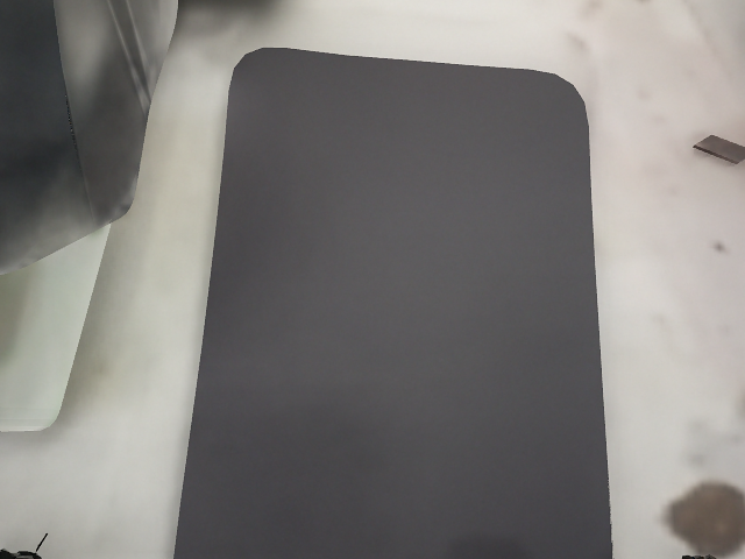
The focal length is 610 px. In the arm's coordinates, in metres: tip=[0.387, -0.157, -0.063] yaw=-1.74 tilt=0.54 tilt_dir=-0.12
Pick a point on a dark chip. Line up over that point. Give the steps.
Dark chip: at (730, 154)
Where the gripper would land: below the picture
Error right in the picture ≈ 0.073 m
Error up in the picture ≈ 0.079 m
Picture right, in the arm's axes = (cos(yaw), sin(yaw)) = (cos(-1.74), sin(-1.74)) = (-0.168, -0.986)
Picture up, in the arm's axes = (-sin(yaw), cos(yaw)) = (0.986, -0.168)
Move = error right · picture right + error up · picture up = 0.073 · (-0.168, -0.986) + 0.079 · (0.986, -0.168) = (0.066, -0.085) m
New position = tip + move = (0.387, -0.157) + (0.066, -0.085) = (0.453, -0.242) m
Length of the move = √(0.066² + (-0.085)²) = 0.108 m
Lined up to begin with (within 0.02 m)? 0.108 ≥ 0.02, so no
